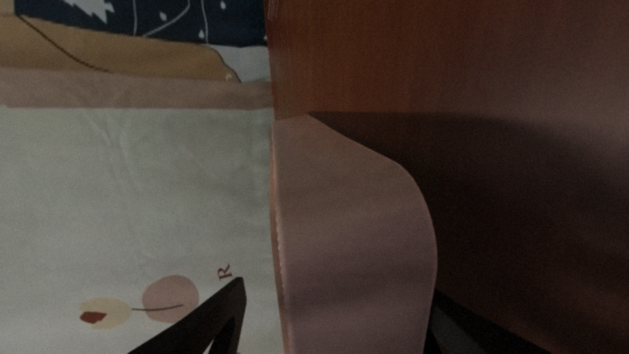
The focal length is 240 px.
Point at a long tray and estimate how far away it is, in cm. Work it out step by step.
Position in the image: (364, 258)
Endpoints: (271, 234), (434, 234)
Size in pixels = 434 − 271 = 163 px
Physical size ≈ 4.6 cm
Depth = focal length × physical size ÷ size in pixels = 240 × 4.6 ÷ 163 = 6.8 cm
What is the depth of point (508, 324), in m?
0.10
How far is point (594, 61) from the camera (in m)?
0.07
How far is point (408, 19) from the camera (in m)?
0.12
